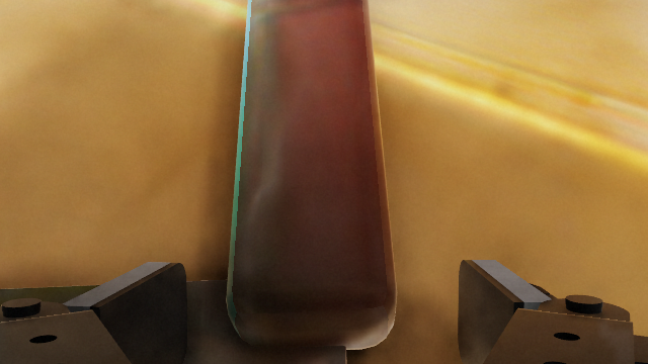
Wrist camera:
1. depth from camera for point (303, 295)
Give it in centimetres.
12.3 centimetres
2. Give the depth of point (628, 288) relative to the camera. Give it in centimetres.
15.0 centimetres
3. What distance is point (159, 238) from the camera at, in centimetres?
16.0 centimetres
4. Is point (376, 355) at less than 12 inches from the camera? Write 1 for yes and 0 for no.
1
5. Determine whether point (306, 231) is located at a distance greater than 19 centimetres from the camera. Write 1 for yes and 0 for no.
0
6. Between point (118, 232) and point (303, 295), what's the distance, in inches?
2.5 inches
